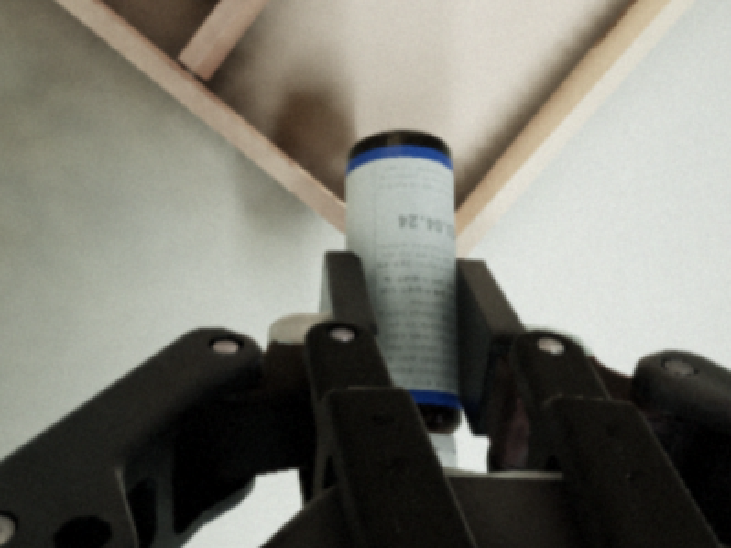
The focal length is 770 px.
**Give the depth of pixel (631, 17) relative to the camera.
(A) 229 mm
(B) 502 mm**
(A)

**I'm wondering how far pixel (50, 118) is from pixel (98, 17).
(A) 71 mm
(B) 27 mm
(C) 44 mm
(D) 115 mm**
(C)

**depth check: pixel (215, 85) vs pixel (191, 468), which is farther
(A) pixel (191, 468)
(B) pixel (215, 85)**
(B)

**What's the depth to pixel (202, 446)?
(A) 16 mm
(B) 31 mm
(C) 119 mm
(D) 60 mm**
(C)

